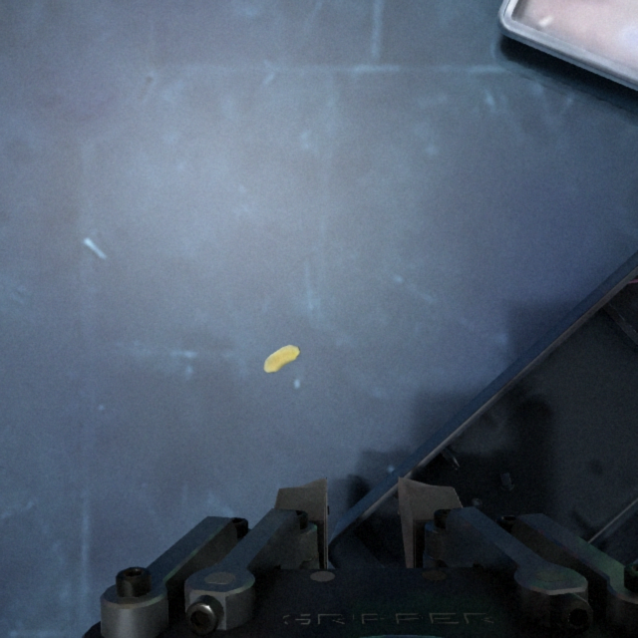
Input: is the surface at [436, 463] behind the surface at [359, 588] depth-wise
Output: yes
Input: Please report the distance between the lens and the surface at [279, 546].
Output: 0.140 metres
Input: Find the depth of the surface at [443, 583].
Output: 0.130 metres
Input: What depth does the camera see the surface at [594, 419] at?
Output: 0.279 metres
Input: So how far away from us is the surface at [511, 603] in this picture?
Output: 0.122 metres
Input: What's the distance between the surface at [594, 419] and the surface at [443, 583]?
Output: 0.170 metres
